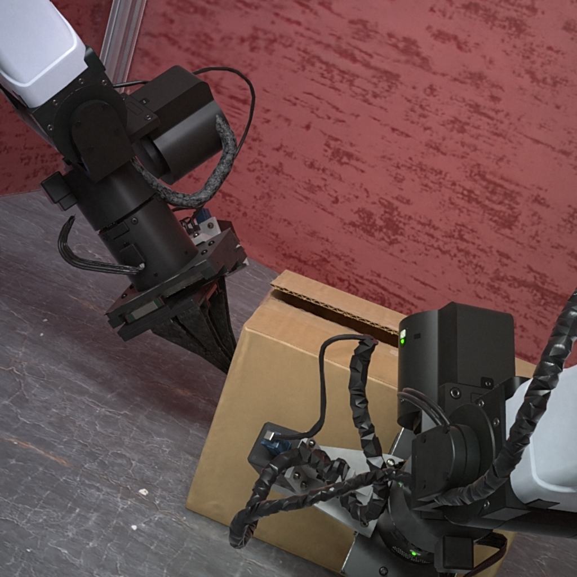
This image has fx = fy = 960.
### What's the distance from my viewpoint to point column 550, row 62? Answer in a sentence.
The depth at point column 550, row 62 is 1.029 m.

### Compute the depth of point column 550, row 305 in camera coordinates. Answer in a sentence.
Point column 550, row 305 appears at a camera distance of 1.086 m.

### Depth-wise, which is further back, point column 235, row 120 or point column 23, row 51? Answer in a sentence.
Of point column 235, row 120 and point column 23, row 51, the one with the larger depth is point column 235, row 120.

